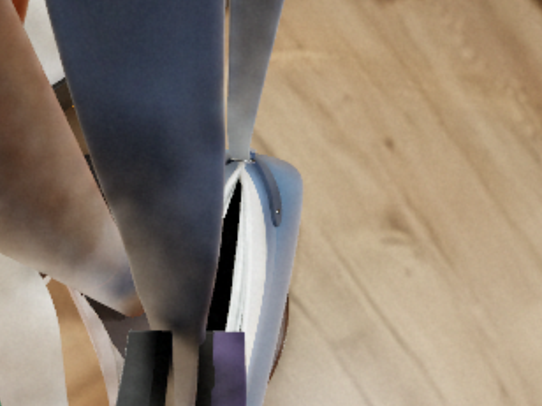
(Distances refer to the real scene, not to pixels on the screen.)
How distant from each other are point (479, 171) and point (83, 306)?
2.605 ft

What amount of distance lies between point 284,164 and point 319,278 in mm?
580

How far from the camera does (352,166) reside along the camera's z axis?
1.319m

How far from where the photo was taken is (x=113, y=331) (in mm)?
1226

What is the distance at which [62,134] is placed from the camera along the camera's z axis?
208mm

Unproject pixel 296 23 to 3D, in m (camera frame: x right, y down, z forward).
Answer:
(0.035, -0.244, 1.343)

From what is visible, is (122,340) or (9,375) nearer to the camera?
(9,375)

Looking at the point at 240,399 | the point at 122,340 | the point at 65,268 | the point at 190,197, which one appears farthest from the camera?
the point at 122,340

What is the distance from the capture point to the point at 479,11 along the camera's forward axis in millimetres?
1377

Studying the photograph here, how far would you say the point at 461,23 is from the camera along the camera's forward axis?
4.496ft

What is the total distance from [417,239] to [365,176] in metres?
0.108

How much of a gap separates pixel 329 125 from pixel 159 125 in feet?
4.099

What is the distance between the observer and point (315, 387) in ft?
4.153

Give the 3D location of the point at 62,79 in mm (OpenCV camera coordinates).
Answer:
(-252, -149, 1186)

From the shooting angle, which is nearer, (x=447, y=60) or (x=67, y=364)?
(x=67, y=364)

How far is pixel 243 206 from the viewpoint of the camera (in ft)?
1.951

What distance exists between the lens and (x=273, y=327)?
2.292 ft

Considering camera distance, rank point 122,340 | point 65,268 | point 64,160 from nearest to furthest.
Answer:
point 64,160, point 65,268, point 122,340

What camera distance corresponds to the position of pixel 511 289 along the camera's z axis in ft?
4.320

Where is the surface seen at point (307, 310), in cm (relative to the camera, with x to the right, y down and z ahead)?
(4.6, 13.8, 128.1)

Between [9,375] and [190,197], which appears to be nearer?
[190,197]

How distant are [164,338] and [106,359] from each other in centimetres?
52.4
